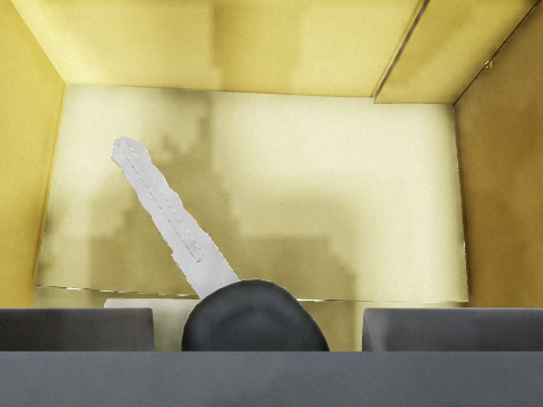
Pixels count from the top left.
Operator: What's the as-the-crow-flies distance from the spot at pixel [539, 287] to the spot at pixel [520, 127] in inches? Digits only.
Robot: 1.6
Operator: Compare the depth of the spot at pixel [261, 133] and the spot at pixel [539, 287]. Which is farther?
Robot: spot at pixel [261, 133]
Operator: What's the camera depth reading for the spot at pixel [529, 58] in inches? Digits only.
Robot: 5.5
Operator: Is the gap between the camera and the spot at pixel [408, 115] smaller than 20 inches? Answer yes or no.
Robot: Yes.
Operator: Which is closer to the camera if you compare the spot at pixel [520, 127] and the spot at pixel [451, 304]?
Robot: spot at pixel [520, 127]
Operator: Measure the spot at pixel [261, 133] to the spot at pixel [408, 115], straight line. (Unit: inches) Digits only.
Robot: 2.0
